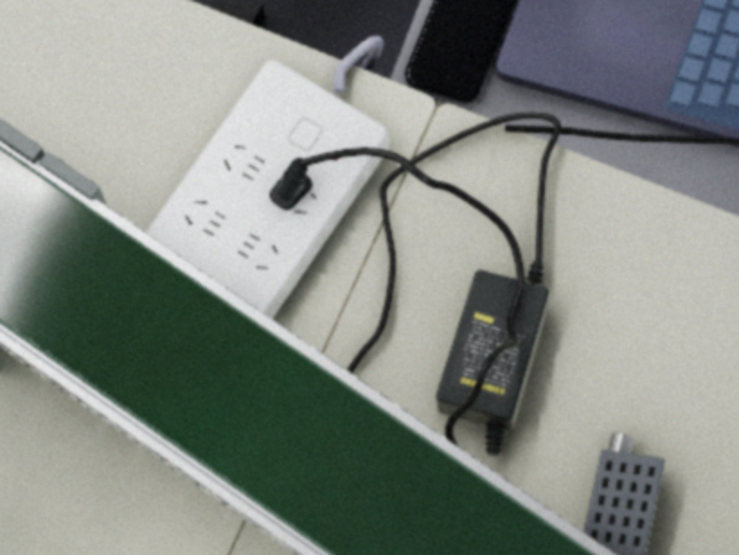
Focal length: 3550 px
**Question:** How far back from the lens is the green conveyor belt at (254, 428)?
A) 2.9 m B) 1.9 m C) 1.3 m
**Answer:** B

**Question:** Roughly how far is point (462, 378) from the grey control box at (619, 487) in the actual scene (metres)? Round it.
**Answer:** 0.1 m

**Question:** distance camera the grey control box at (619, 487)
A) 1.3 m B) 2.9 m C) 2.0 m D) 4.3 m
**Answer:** C

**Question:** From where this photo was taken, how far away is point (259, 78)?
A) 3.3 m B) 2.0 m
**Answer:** B

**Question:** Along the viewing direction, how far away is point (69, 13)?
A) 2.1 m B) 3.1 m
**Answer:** A

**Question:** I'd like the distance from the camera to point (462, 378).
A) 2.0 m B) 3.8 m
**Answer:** A

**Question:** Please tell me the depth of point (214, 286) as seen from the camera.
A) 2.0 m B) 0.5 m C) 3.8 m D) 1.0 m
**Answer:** A

